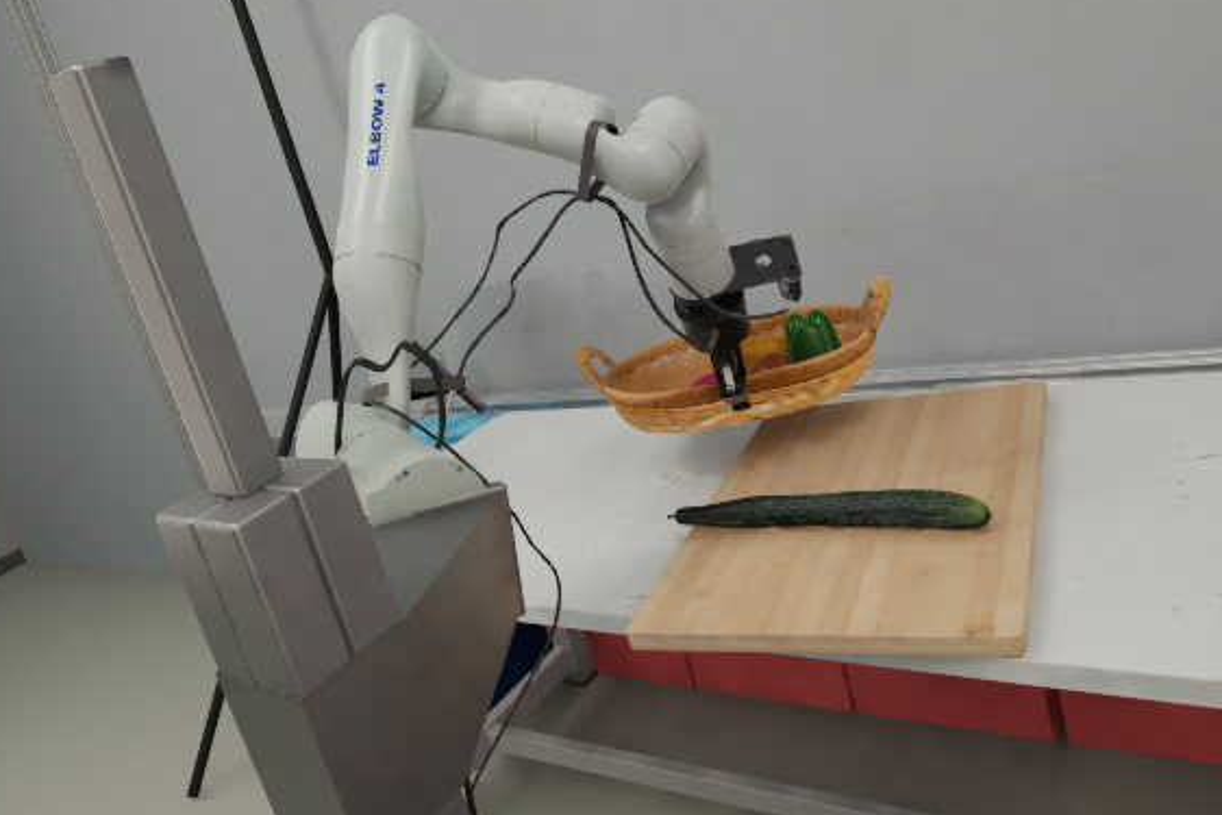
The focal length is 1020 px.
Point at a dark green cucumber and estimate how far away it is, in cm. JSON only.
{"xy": [818, 511], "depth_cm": 106.7}
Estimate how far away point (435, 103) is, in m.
1.12
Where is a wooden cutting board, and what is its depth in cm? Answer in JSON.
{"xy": [807, 570], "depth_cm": 100.7}
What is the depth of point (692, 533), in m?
1.16
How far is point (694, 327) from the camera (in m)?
1.12
